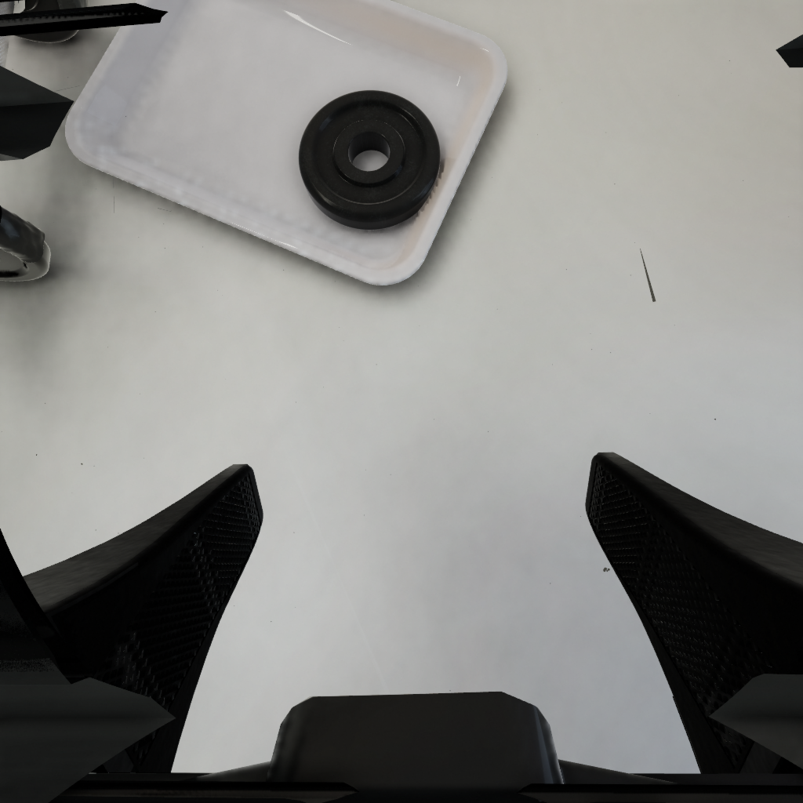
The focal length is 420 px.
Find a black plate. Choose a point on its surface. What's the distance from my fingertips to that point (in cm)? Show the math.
Where the fingertips would meet: at (420, 485), depth ≈ 12.7 cm
Black plate: at (373, 131), depth ≈ 27.8 cm
Ahead = object depth − fingertip depth = 27.8 − 12.7 = 15.1 cm
Right of the fingertips ≈ -2.4 cm
Down from the fingertips ≈ -20.5 cm
Distance = √(ahead² + right² + down²) = √(15.1² + (-2.4)² + (-20.5)²) = 25.6 cm
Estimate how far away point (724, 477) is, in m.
0.266
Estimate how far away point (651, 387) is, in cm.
27.5
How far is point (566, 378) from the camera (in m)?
0.276
